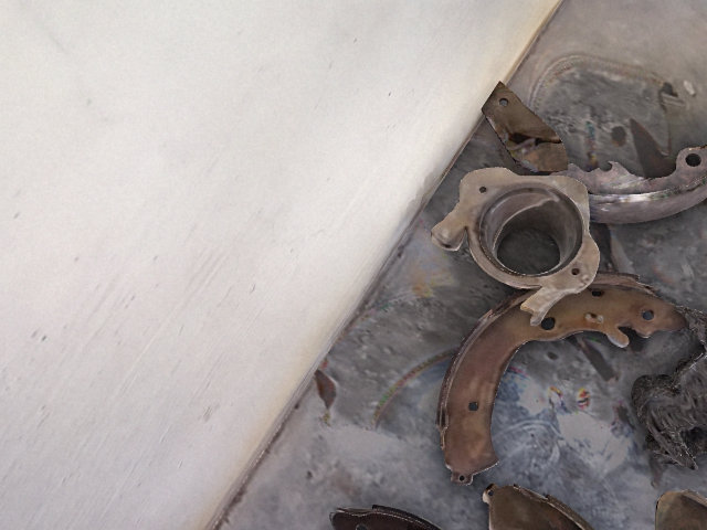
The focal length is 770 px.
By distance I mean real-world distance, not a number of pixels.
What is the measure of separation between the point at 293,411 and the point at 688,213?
33.8cm

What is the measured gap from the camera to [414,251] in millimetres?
618

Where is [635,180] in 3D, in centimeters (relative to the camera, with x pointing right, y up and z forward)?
(21.3, 6.4, 58.2)

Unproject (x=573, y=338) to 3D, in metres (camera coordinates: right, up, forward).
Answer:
(0.164, -0.055, 0.573)

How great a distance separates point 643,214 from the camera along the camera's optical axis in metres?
0.579

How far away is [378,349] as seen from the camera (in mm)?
595

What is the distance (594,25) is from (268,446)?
44.2 centimetres

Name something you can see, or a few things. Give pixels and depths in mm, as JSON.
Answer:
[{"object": "brake shoe", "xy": [613, 205], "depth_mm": 566}]

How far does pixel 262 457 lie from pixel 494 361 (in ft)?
0.616

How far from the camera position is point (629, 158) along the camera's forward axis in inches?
24.15

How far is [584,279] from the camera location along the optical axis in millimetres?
530

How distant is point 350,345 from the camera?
60.0cm

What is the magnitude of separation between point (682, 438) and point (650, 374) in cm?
5.0

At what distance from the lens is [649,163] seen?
0.609m

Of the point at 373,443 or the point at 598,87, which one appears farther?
the point at 598,87

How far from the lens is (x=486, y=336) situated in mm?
565

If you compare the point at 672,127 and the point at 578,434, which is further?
the point at 672,127

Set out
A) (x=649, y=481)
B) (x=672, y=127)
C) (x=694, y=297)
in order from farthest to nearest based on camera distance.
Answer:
(x=672, y=127) > (x=694, y=297) > (x=649, y=481)
